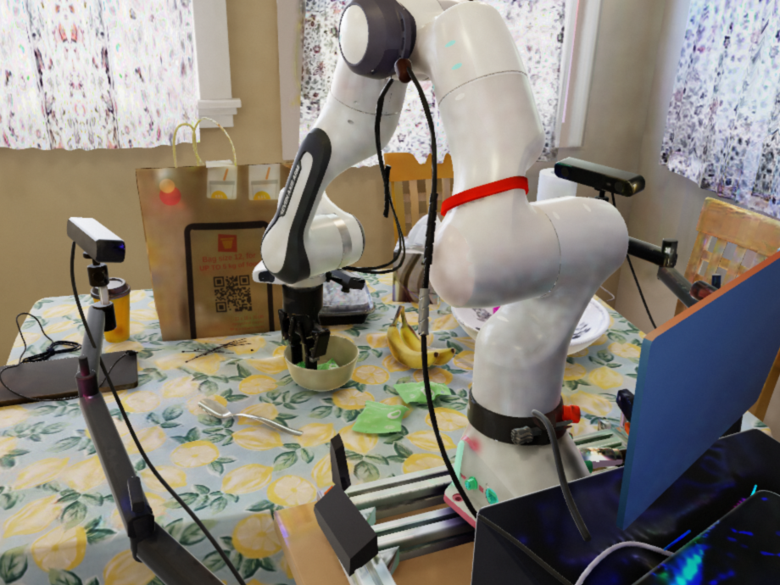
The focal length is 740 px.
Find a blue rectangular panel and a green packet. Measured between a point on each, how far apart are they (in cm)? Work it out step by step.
Blue rectangular panel: pixel (743, 326), depth ~ 60.7 cm
Green packet: pixel (385, 417), depth ~ 130.8 cm
Gap in the image plane ~ 32.6 cm
Depth gap = 130.8 - 60.7 = 70.1 cm
Total distance = sqrt(gap in the image plane**2 + depth gap**2) = sqrt(32.6**2 + 70.1**2) = 77.3 cm
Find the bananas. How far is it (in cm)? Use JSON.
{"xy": [411, 356], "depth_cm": 148.8}
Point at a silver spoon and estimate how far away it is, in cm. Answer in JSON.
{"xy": [218, 410], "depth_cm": 135.3}
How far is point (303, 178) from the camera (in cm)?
110.0
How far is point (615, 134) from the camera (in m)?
2.628
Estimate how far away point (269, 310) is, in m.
1.635
